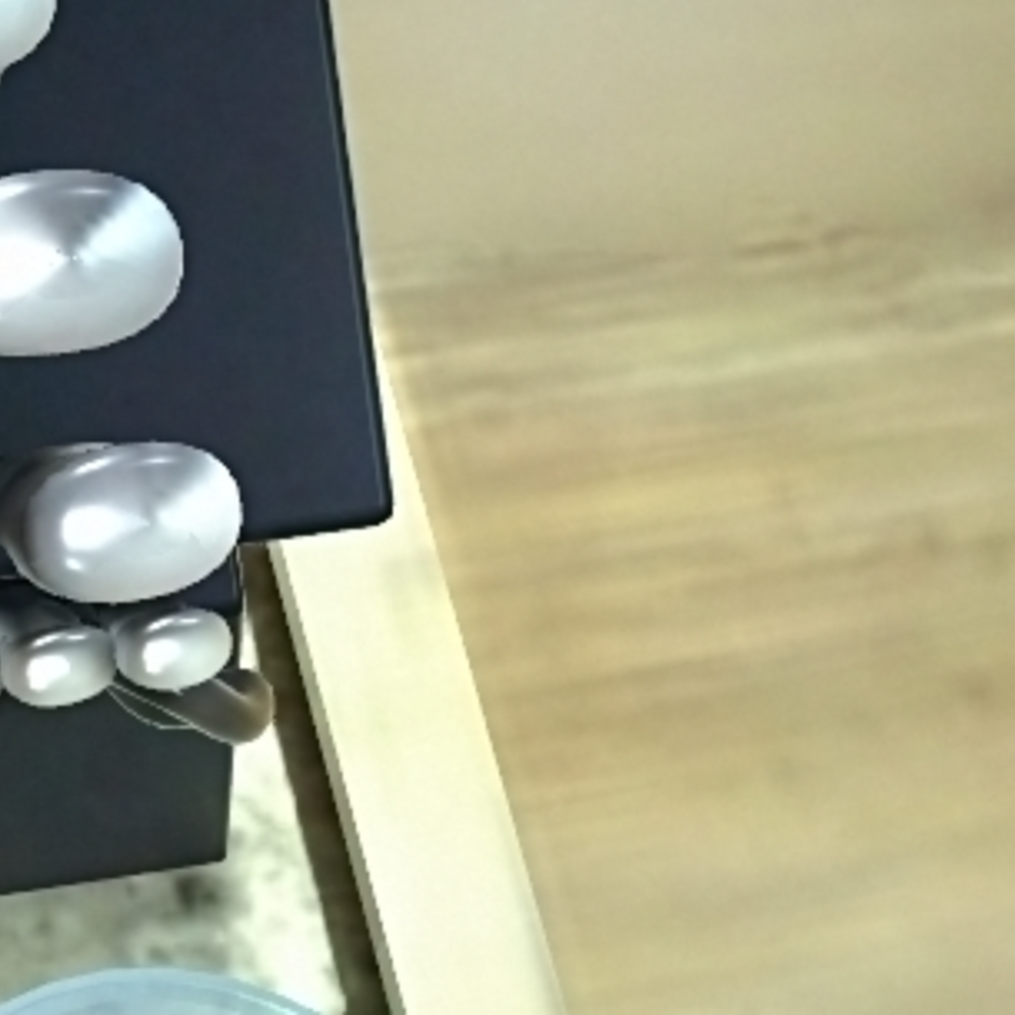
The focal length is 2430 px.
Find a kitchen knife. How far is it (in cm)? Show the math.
Location: (158, 527)
Edges: (108, 442), (108, 601)
Size in pixels = 601 - 442 = 159 px
True size ≈ 1.6 cm
Depth = focal length · true size / size in pixels = 2430 · 1.6 / 159 = 24.5 cm
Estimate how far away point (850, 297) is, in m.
0.554
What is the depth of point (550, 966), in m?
0.468
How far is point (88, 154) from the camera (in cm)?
36.0
